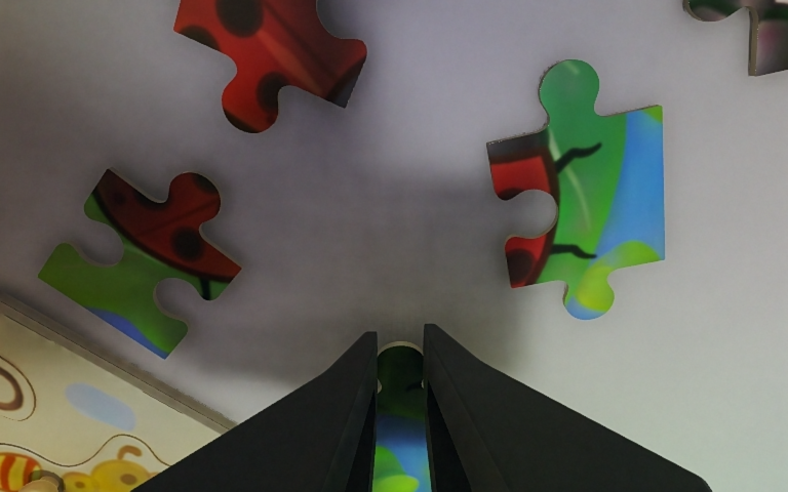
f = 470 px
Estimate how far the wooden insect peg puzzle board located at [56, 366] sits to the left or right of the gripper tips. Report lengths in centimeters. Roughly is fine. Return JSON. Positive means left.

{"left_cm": 10}

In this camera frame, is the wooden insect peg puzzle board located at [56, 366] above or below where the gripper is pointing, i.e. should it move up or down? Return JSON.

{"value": "down"}

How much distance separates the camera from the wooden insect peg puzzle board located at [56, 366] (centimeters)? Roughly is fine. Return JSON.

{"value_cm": 14}

